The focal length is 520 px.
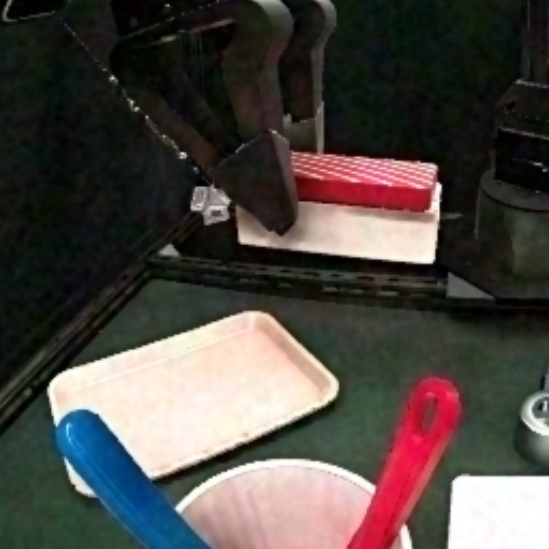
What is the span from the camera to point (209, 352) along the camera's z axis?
1.562ft

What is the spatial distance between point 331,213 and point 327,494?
13.5 centimetres

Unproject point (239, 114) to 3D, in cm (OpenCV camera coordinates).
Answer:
(-1.1, -4.6, 14.5)

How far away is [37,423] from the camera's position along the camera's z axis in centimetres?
40.2

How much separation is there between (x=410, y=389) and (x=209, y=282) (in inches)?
10.66

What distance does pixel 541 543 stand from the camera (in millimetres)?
260

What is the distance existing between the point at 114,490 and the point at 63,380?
289 mm

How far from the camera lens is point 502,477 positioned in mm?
312

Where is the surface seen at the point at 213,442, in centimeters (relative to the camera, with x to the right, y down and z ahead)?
(-4.8, 12.8, 37.9)

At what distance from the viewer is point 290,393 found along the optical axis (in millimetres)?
421

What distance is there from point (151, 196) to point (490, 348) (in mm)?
453

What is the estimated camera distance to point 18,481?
0.346 m

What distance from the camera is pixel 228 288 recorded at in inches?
22.75

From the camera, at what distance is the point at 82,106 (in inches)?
19.90

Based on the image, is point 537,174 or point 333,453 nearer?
point 333,453
